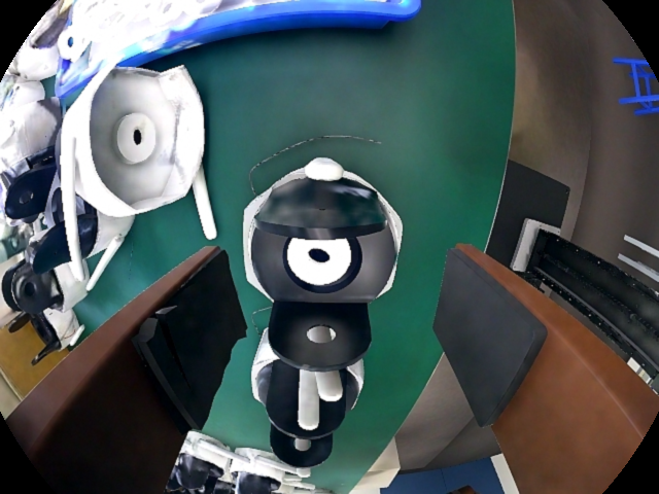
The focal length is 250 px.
Please compare the white ring @ (306, 267) and the surface at (253, 478) and say which is nearer to the camera.
=> The white ring @ (306, 267)
Which is the more faraway one, the surface at (538, 189) or the surface at (199, 130)?
=> The surface at (538, 189)
distance camera the surface at (328, 55)
=> 0.185 m
